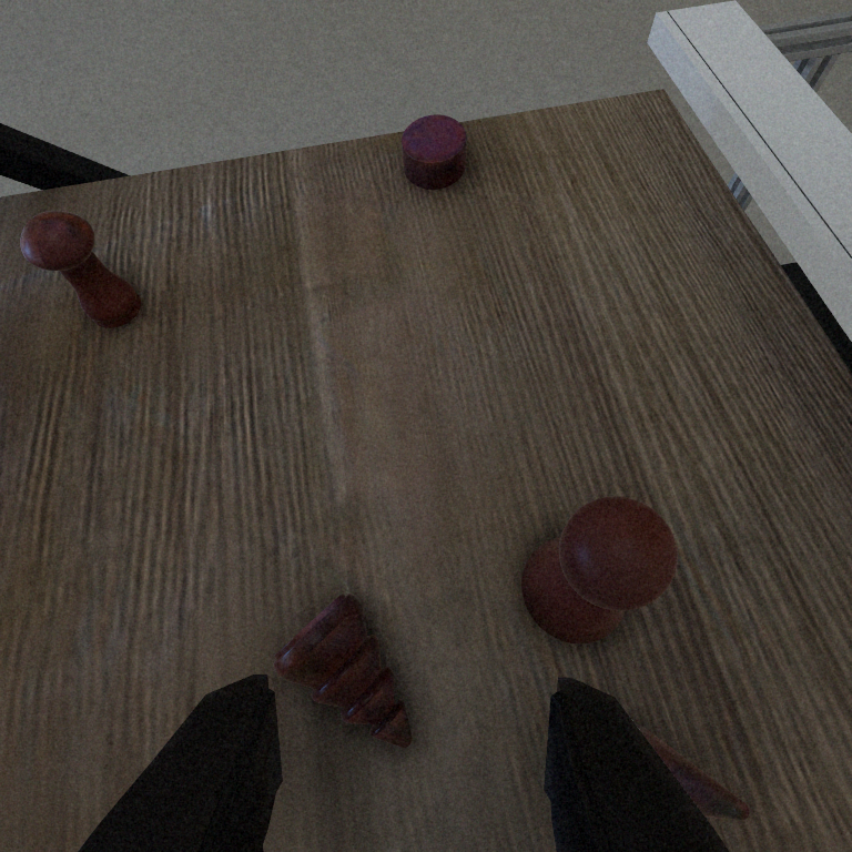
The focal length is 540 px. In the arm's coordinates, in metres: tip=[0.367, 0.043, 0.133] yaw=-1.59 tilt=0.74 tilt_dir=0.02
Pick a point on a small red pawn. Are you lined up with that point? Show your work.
Small red pawn: at (44, 247)
Where the gripper would land if lowered vertically: (429, 711)
Offset right in the picture ~ -0.155 m
Offset up in the picture ~ 0.170 m
Picture right, in the arm's axes = (cos(yaw), sin(yaw)) = (cos(-1.59), sin(-1.59)) = (-0.019, -1.000)
Picture up, in the arm's axes = (-sin(yaw), cos(yaw)) = (1.000, -0.019)
Move = offset right * picture right + offset up * picture up = -0.155 * (-0.019, -1.000) + 0.170 * (1.000, -0.019) = (0.173, 0.152) m
Target = tip + move = (0.367, 0.043) + (0.173, 0.152) = (0.540, 0.195) m
Length of the move = sqrt(0.173**2 + 0.152**2) = 0.230 m
Lined up (within 0.02 m)? 0.230 >= 0.02, so no
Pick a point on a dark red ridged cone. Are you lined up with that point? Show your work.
Dark red ridged cone: at (336, 667)
Where the gripper would land if lowered vertically: (429, 711)
Offset right in the picture ~ -0.028 m
Offset up in the picture ~ 0.013 m
Picture right, in the arm's axes = (cos(yaw), sin(yaw)) = (cos(-1.59), sin(-1.59)) = (-0.019, -1.000)
Picture up, in the arm's axes = (-sin(yaw), cos(yaw)) = (1.000, -0.019)
Move = offset right * picture right + offset up * picture up = -0.028 * (-0.019, -1.000) + 0.013 * (1.000, -0.019) = (0.014, 0.028) m
Target = tip + move = (0.367, 0.043) + (0.014, 0.028) = (0.381, 0.071) m
Length of the move = sqrt(0.014**2 + 0.028**2) = 0.031 m
Lined up (within 0.02 m)? 0.031 >= 0.02, so no
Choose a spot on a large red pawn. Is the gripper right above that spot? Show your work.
Large red pawn: at (614, 577)
Where the gripper would land if lowered vertically: (429, 711)
Offset right in the picture ~ 0.049 m
Offset up in the picture ~ 0.033 m
Picture right, in the arm's axes = (cos(yaw), sin(yaw)) = (cos(-1.59), sin(-1.59)) = (-0.019, -1.000)
Picture up, in the arm's axes = (-sin(yaw), cos(yaw)) = (1.000, -0.019)
Move = offset right * picture right + offset up * picture up = 0.049 * (-0.019, -1.000) + 0.033 * (1.000, -0.019) = (0.032, -0.050) m
Target = tip + move = (0.367, 0.043) + (0.032, -0.050) = (0.399, -0.007) m
Length of the move = sqrt(0.032**2 + (-0.050)**2) = 0.059 m
Lined up (within 0.02 m)? 0.059 >= 0.02, so no
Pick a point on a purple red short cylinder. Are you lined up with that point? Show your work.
Purple red short cylinder: at (430, 160)
Where the gripper would land if lowered vertically: (429, 711)
Offset right in the picture ~ 0.003 m
Offset up in the picture ~ 0.261 m
Picture right, in the arm's axes = (cos(yaw), sin(yaw)) = (cos(-1.59), sin(-1.59)) = (-0.019, -1.000)
Picture up, in the arm's axes = (-sin(yaw), cos(yaw)) = (1.000, -0.019)
Move = offset right * picture right + offset up * picture up = 0.003 * (-0.019, -1.000) + 0.261 * (1.000, -0.019) = (0.261, -0.008) m
Target = tip + move = (0.367, 0.043) + (0.261, -0.008) = (0.628, 0.035) m
Length of the move = sqrt(0.261**2 + (-0.008)**2) = 0.261 m
Lined up (within 0.02 m)? 0.261 >= 0.02, so no
